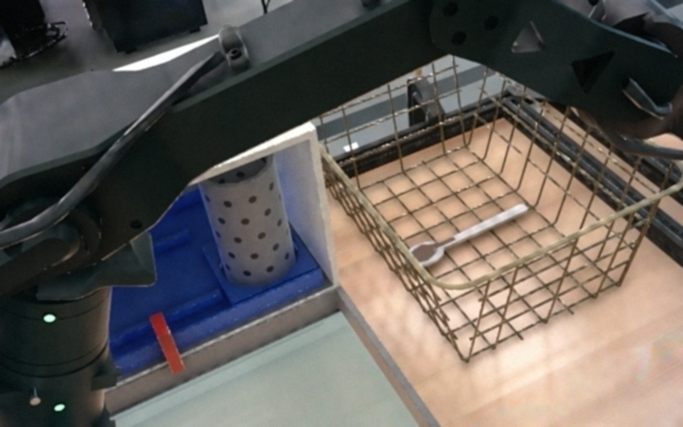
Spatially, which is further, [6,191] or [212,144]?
[212,144]

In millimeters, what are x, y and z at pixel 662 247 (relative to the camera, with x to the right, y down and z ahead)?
(278, 30, 666)

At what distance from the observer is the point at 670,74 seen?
0.33 m

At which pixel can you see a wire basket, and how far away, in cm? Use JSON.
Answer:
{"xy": [369, 209], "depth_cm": 56.6}

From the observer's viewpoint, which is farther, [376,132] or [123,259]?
[376,132]

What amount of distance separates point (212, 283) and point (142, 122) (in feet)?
1.10

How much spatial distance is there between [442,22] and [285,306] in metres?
0.34

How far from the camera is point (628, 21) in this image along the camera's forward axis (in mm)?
319

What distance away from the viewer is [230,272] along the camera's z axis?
1.974 feet

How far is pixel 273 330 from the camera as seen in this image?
602 mm

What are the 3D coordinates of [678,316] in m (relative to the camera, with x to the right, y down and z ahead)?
(0.271, 0.082, 0.618)

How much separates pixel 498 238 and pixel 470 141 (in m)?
0.14

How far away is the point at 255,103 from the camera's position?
308mm

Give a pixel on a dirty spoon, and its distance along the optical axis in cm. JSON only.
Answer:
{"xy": [432, 251], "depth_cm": 68.6}

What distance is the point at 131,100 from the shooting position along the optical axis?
0.31 metres

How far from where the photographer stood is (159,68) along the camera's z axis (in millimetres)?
324

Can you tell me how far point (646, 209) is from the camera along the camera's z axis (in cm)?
68.9

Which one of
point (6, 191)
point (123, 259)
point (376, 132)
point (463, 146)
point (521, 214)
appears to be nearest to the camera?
point (6, 191)

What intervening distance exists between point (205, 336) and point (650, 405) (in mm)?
332
